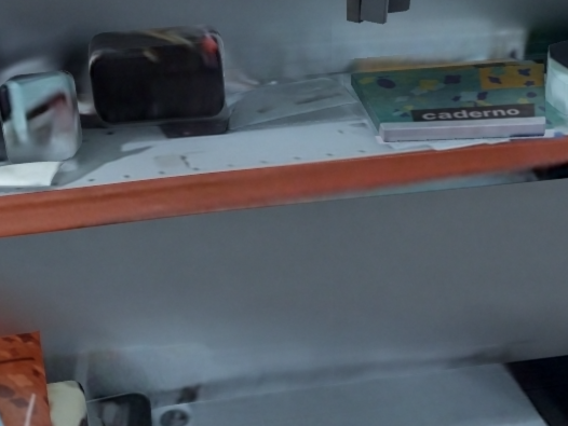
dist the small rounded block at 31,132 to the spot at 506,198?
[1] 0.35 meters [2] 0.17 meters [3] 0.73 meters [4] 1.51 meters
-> [3]
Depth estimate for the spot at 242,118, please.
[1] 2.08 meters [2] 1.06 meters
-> [2]
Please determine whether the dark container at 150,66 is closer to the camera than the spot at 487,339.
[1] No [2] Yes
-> [2]
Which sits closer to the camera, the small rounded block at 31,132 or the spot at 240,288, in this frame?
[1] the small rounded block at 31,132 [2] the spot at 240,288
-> [1]
